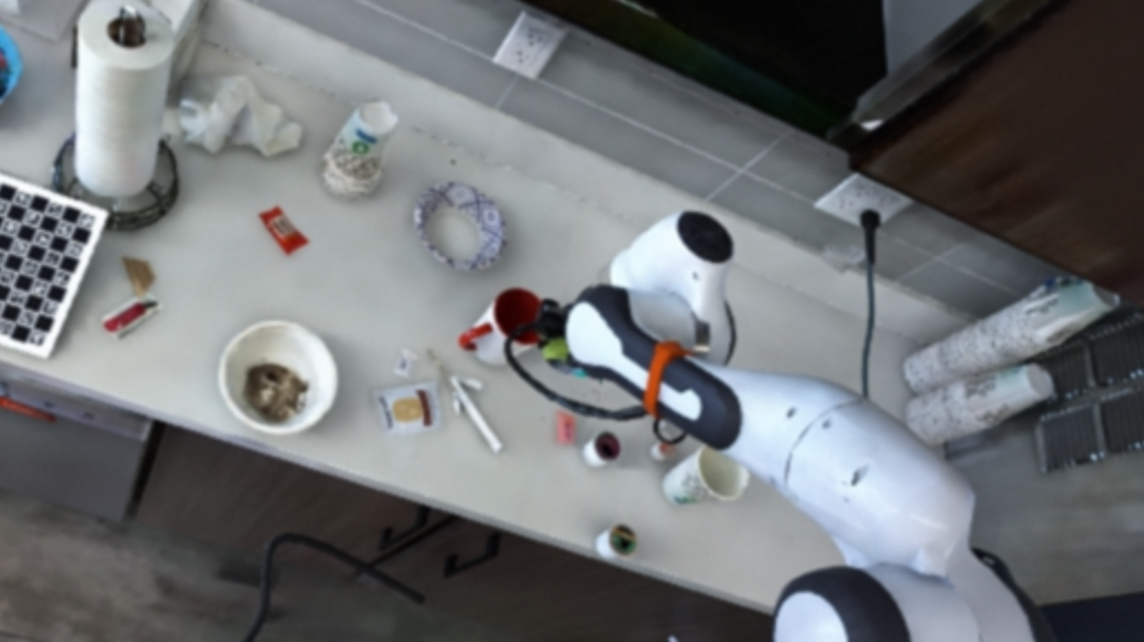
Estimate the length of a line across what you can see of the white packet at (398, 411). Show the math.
True span ≈ 9.3 cm
Edges: (376, 415), (439, 405)
Span in the image = √((439 − 376)² + (415 − 405)²) = 64 px
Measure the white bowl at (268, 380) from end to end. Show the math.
True span ≈ 15.4 cm
Edges: (218, 377), (336, 377)
Span in the image = 336 − 218 = 118 px
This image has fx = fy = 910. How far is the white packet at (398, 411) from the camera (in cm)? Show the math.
Distance from the camera = focal length × true span / span in the image = 910 × 9.3 / 64 = 132.2 cm
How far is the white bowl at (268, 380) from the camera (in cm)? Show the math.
Distance from the camera = focal length × true span / span in the image = 910 × 15.4 / 118 = 118.8 cm
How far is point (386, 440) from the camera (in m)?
1.264
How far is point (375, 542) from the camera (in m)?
1.625
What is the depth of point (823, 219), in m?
1.536
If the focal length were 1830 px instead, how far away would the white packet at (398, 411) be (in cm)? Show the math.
Distance from the camera = focal length × true span / span in the image = 1830 × 9.3 / 64 = 265.9 cm
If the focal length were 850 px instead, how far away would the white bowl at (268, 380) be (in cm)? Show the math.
Distance from the camera = focal length × true span / span in the image = 850 × 15.4 / 118 = 110.9 cm
